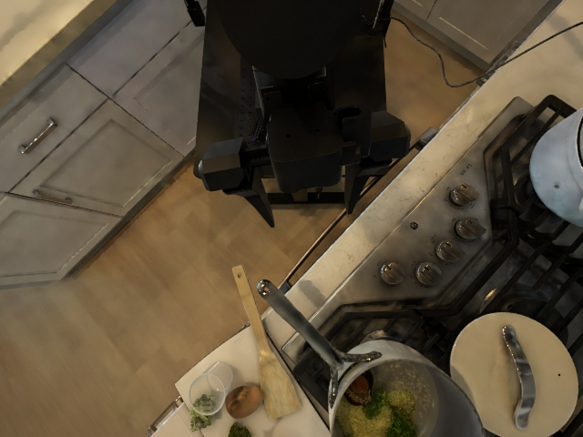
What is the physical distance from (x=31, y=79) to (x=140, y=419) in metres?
1.722

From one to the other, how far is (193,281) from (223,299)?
8.79 inches

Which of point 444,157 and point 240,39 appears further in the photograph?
point 444,157

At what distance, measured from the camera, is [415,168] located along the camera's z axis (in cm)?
53.5

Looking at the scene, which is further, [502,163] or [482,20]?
[482,20]

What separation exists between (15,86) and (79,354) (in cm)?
153.6

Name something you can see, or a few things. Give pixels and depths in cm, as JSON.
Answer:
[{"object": "mushroom", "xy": [244, 399], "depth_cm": 43.6}, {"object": "white dutch oven", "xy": [556, 163], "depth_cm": 40.2}, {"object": "hob grate", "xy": [540, 245], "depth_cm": 45.3}, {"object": "white saucepan", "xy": [404, 364], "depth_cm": 42.9}]

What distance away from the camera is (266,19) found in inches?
3.70

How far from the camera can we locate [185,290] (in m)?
1.470

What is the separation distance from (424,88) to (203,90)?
4.756 feet

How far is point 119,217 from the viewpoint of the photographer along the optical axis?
4.613 ft

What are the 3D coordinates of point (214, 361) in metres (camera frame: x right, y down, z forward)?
(-0.161, 0.298, 0.494)

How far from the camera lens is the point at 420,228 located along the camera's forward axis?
1.655 ft

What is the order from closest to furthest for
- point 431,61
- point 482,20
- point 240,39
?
1. point 240,39
2. point 482,20
3. point 431,61

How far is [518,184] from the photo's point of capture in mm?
469

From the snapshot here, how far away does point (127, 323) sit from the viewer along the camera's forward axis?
146.5cm

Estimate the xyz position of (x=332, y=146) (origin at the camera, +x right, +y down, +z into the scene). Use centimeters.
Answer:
(2.6, -4.5, 14.9)

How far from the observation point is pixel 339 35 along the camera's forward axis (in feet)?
0.323
